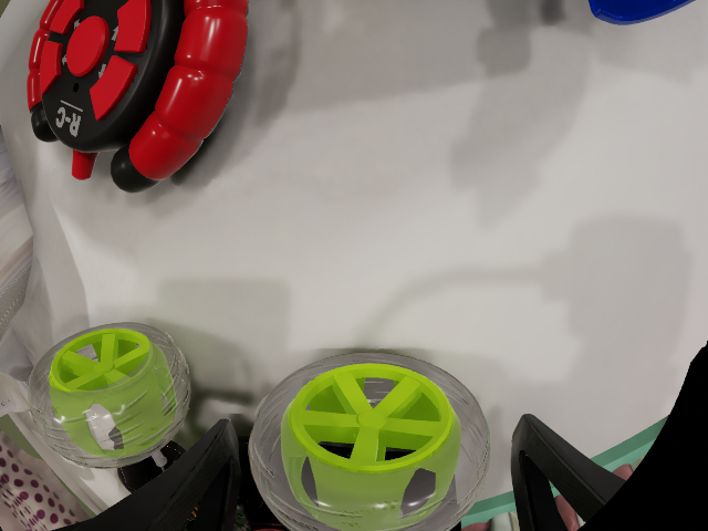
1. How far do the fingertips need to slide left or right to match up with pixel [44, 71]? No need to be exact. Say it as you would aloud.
Twelve centimetres left
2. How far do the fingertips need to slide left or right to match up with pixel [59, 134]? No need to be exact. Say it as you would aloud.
Eleven centimetres left
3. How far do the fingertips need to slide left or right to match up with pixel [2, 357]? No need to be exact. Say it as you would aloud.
Twenty-six centimetres left
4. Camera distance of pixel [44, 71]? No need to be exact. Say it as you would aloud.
Eight centimetres
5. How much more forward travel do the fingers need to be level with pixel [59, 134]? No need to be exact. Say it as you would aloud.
Three centimetres
